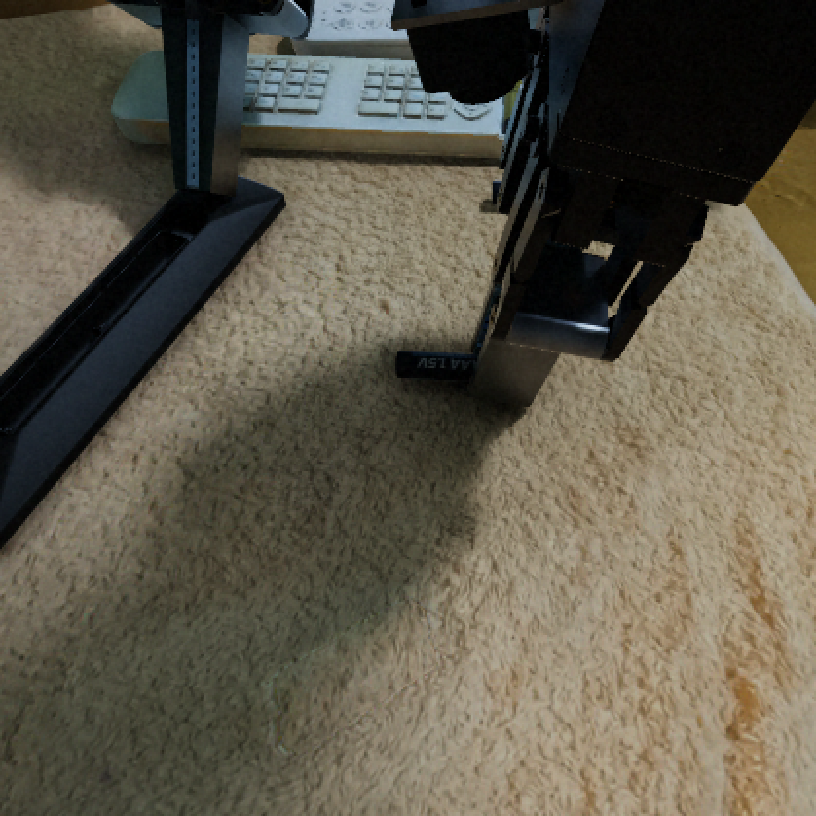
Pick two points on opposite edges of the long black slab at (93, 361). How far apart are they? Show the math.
Real size ≈ 3.8 cm
Endpoints: (52, 322), (128, 395)
Size in the image = √((128 − 52)² + (395 − 322)²) = 105 px
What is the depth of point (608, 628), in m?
0.22
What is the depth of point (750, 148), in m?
0.13
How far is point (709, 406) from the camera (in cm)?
26.7
